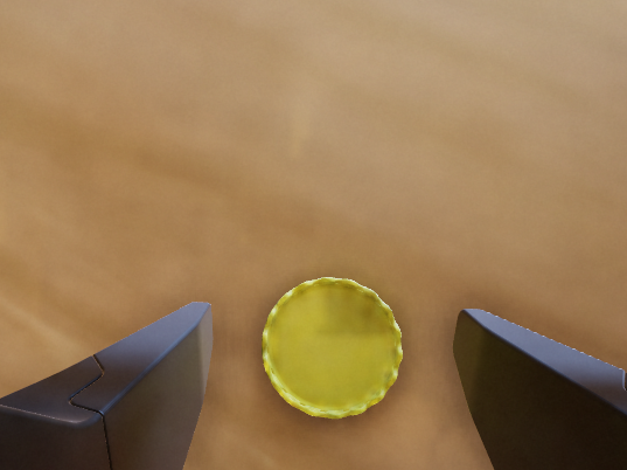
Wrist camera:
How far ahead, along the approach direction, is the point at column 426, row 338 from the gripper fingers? 11 mm
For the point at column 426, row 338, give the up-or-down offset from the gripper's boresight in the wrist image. 8 mm down
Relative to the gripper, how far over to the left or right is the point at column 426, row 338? 24 mm right
